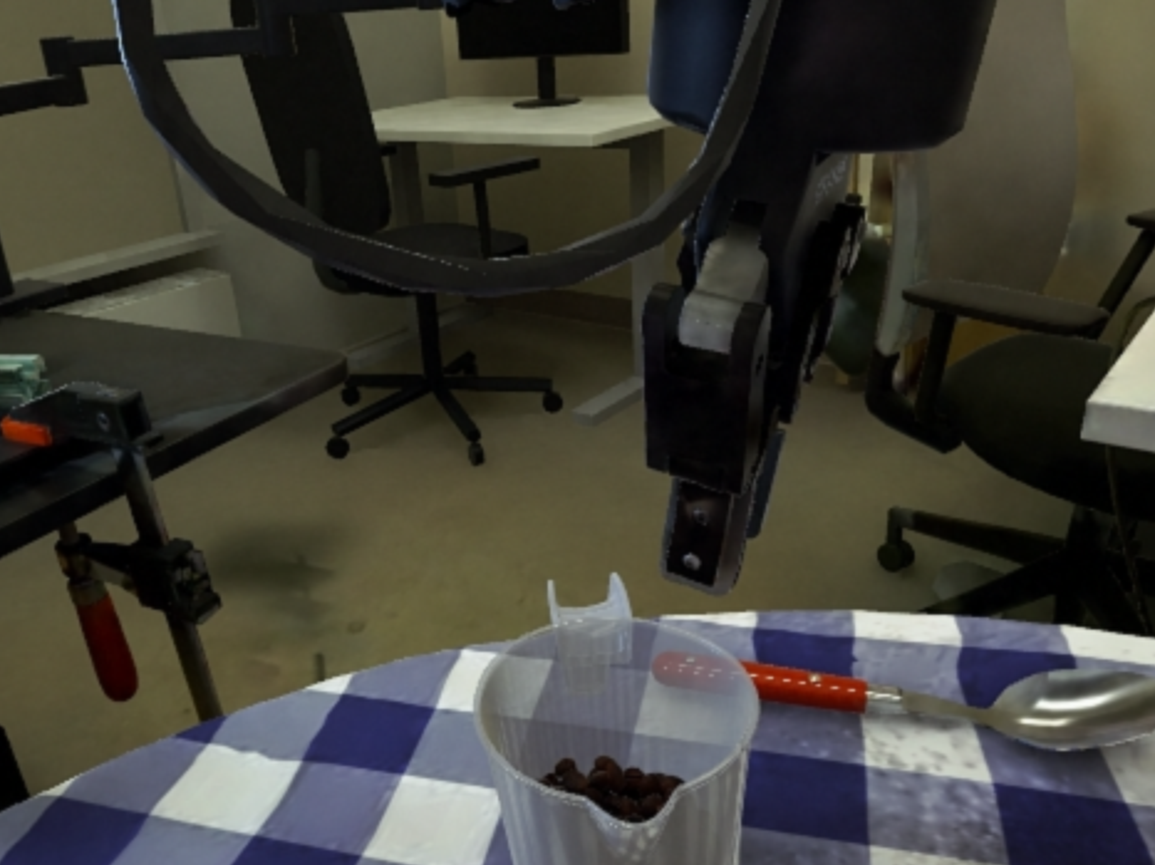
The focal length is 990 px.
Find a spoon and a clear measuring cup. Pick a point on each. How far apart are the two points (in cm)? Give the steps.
Spoon: pixel (1067, 710), depth ≈ 38.3 cm
Clear measuring cup: pixel (556, 838), depth ≈ 26.8 cm
Offset in the image plane ≈ 20.4 cm
Depth offset = 38.3 - 26.8 = 11.5 cm
Distance = sqrt(offset in the image plane^2 + depth offset^2) = sqrt(20.4^2 + 11.5^2) = 23.4 cm
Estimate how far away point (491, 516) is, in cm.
215.6
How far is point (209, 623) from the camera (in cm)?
185.6
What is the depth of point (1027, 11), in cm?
149.7
